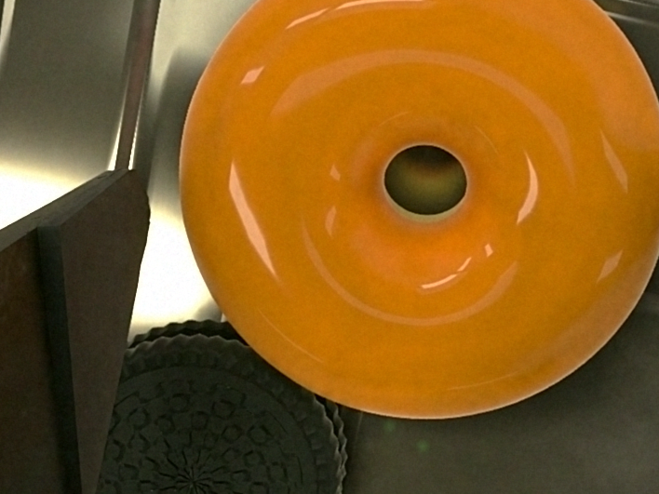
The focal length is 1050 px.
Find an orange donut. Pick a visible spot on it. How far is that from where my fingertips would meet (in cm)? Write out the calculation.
Where the fingertips would meet: pixel (431, 145), depth ~ 14.3 cm
Orange donut: pixel (458, 308), depth ~ 14.4 cm
Forward = object depth - fingertip depth = 14.4 - 14.3 = 0.1 cm
Right of the fingertips ~ 0.4 cm
Down from the fingertips ~ 2.2 cm
Straight-line distance = sqrt(forward**2 + right**2 + down**2) = sqrt(0.1**2 + 0.4**2 + 2.2**2) = 2.2 cm
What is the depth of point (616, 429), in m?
0.176
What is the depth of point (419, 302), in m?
0.144
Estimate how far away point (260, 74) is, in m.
0.138
